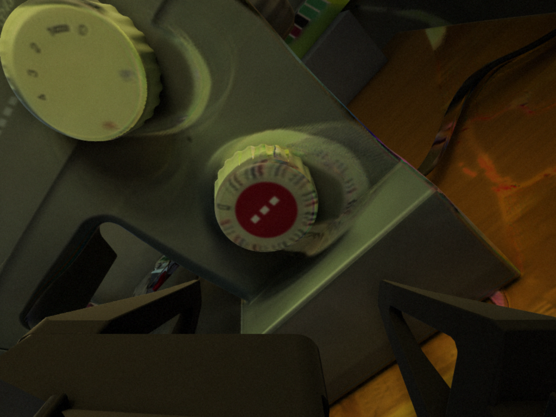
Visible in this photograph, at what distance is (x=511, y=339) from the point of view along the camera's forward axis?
0.235 ft

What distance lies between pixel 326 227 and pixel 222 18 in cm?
12.1

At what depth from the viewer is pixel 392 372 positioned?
0.20 meters

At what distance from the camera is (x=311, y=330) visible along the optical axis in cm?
17.4

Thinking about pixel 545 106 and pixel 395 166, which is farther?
pixel 545 106

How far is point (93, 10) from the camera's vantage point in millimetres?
106

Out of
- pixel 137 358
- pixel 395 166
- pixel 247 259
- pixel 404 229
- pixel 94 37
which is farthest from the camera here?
pixel 247 259

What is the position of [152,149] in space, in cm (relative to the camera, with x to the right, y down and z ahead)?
(-6.4, -3.0, 15.2)

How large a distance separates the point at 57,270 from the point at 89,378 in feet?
0.51

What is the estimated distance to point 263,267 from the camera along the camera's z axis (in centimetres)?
19.4

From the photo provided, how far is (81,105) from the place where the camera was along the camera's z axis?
0.392 feet

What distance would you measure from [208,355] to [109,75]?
10.9 centimetres

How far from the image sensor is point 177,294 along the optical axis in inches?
4.59

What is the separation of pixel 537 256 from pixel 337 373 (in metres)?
0.14

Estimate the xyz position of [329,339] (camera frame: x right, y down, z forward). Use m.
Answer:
(0.031, 0.078, 0.179)

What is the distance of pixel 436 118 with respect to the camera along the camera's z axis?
1.002 feet

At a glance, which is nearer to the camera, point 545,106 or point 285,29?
point 285,29
